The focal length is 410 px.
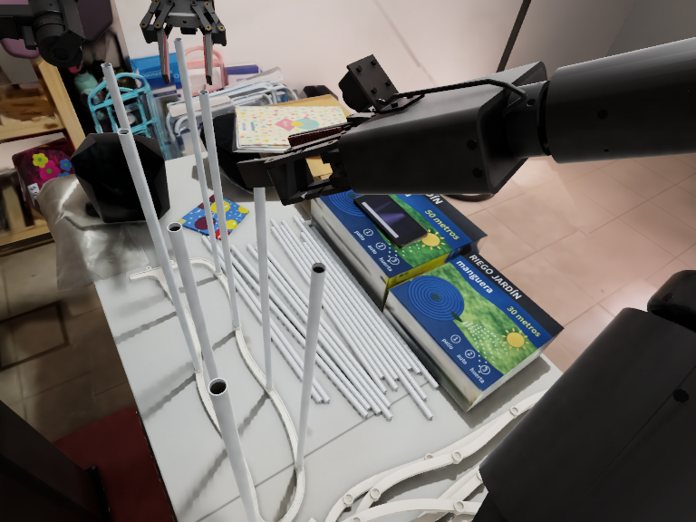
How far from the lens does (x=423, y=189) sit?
0.23 m

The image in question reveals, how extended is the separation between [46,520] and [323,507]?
2.433 feet

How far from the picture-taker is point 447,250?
87.8cm

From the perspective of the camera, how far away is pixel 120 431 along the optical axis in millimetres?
1311

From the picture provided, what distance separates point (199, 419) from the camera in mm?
706

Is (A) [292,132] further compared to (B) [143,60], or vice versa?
(B) [143,60]

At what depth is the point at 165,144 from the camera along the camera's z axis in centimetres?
185.6

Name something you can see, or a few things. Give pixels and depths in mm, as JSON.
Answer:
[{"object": "plastic bag", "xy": [91, 254], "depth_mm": 903}, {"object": "hose box", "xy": [451, 328], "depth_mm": 780}, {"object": "white tube", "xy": [235, 454], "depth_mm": 317}]

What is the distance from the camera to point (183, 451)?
2.195ft

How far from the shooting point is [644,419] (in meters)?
0.14

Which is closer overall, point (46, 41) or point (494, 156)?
point (494, 156)

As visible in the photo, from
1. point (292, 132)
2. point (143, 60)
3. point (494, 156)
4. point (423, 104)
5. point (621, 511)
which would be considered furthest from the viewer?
point (143, 60)

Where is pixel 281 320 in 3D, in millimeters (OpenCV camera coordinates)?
(-137, 122, 851)

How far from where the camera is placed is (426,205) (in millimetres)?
965

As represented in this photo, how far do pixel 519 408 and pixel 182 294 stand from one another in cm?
69.6

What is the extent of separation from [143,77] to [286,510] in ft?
5.19

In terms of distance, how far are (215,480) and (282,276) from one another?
419mm

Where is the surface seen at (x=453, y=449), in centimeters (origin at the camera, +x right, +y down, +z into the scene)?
(18.1, 32.4, 71.0)
